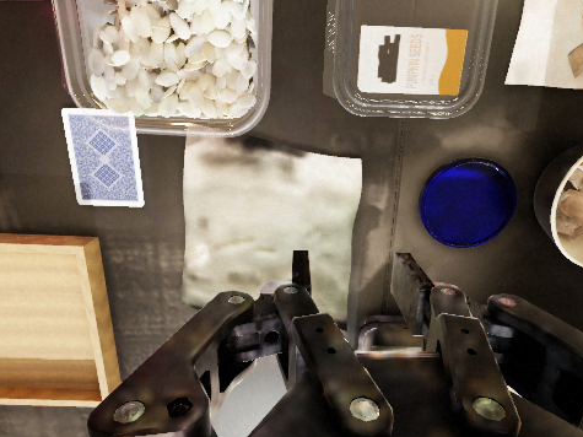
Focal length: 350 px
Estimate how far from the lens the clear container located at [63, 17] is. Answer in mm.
248 millimetres

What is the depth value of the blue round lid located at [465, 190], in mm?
320 millimetres

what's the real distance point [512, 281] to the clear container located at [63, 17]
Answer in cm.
44.5 centimetres

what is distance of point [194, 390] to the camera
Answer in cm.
8.0 centimetres

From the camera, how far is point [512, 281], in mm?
356 millimetres

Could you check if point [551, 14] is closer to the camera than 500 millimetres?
yes

